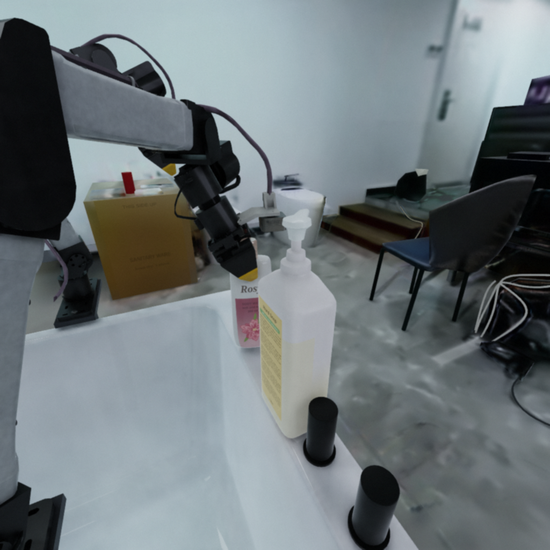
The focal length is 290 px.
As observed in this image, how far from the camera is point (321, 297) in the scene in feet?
1.09

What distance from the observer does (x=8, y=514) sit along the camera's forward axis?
209mm

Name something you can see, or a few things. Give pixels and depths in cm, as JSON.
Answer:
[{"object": "black tap knob", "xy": [379, 492], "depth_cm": 27.5}, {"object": "white soap pump bottle", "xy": [307, 335], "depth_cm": 33.4}]

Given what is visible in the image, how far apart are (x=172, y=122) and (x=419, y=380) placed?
4.424 feet

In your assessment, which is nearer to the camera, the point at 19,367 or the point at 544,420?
the point at 19,367

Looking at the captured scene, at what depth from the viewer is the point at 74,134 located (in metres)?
0.23

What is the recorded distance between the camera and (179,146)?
346mm

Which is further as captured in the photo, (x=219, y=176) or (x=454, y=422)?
(x=454, y=422)

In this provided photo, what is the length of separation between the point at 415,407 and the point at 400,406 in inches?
2.23

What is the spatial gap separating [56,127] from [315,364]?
0.34 meters

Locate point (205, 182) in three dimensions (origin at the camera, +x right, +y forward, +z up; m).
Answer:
(-0.101, 0.420, 0.135)

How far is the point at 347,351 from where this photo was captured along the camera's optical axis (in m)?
1.42

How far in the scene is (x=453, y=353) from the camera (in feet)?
4.61

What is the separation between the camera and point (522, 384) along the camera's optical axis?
122.7 centimetres

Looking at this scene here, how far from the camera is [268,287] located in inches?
14.04

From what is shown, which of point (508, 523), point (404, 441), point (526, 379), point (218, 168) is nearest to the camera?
point (218, 168)

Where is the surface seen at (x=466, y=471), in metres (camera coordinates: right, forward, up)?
(0.612, 0.912, -0.627)

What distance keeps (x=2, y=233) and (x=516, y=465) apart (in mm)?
1376
